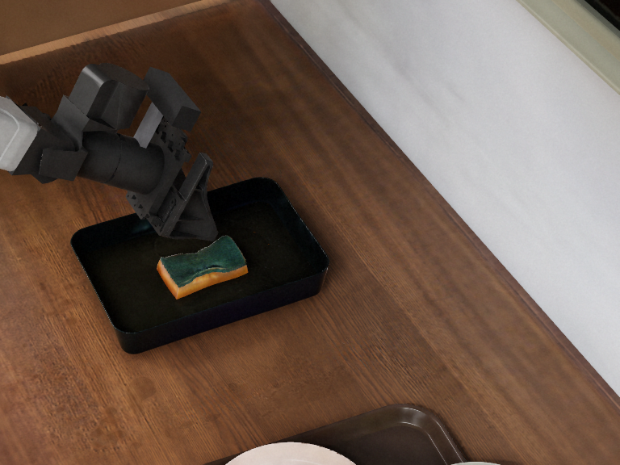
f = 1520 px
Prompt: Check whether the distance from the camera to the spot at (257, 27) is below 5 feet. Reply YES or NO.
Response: NO.

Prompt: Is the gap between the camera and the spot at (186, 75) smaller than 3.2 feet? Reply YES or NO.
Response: NO.

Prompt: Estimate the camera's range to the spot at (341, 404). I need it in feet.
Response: Approx. 5.5 feet.

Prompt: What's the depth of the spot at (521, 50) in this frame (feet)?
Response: Approx. 5.4 feet.

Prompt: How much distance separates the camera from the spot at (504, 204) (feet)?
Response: Approx. 5.9 feet.

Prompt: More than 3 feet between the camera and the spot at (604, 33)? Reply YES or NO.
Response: YES.

